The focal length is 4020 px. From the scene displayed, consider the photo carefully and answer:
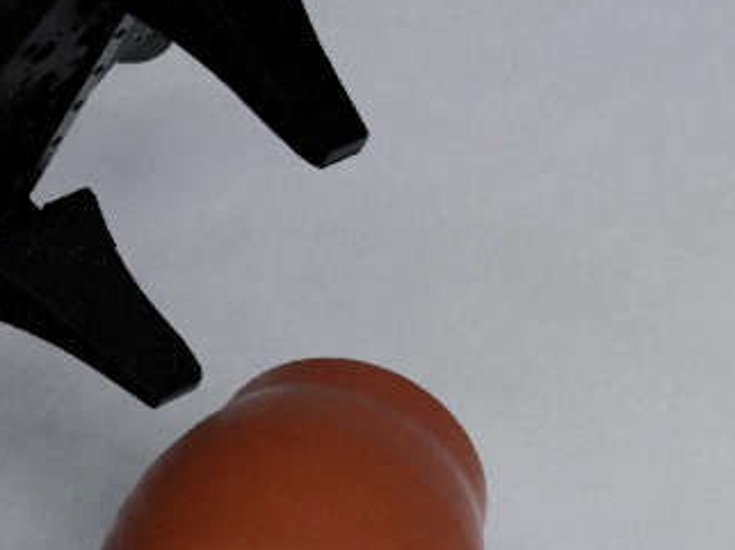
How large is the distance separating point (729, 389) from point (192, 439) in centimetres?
25.4

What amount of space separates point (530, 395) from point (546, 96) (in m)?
0.144

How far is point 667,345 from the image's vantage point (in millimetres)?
1280

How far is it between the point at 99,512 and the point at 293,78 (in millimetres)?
214

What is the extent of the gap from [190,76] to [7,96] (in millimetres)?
269

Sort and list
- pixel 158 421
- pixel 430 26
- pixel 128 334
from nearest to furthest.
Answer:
1. pixel 128 334
2. pixel 158 421
3. pixel 430 26

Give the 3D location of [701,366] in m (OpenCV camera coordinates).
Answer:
(0.106, 0.029, 1.272)

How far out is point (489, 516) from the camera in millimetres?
1231

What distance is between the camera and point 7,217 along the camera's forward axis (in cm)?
116.7

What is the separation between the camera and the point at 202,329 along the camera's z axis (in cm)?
130.2

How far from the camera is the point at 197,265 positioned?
4.345 feet

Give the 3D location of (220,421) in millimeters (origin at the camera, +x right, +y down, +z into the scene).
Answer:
(-39, 39, 1070)

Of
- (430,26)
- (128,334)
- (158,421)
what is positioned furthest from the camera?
(430,26)

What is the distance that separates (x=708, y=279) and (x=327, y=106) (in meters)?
0.251

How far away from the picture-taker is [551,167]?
1.346 m

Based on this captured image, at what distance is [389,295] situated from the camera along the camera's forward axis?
1307 mm

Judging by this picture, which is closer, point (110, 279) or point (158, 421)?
point (110, 279)

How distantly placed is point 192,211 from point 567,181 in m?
0.125

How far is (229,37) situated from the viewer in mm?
1075

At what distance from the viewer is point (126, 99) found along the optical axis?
4.557 ft

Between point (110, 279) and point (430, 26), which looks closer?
point (110, 279)

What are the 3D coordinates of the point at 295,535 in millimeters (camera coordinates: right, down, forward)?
(-18, 66, 1024)
